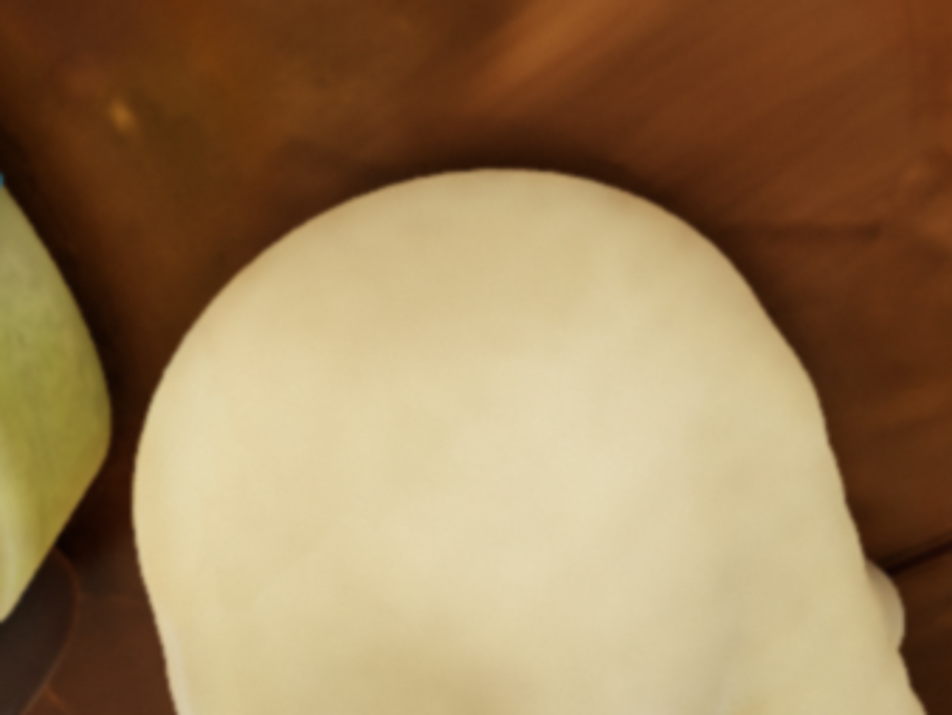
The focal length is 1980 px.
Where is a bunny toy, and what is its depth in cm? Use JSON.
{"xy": [406, 547], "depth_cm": 11.6}
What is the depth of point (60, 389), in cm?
16.3
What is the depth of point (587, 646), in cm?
12.0
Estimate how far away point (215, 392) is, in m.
0.123
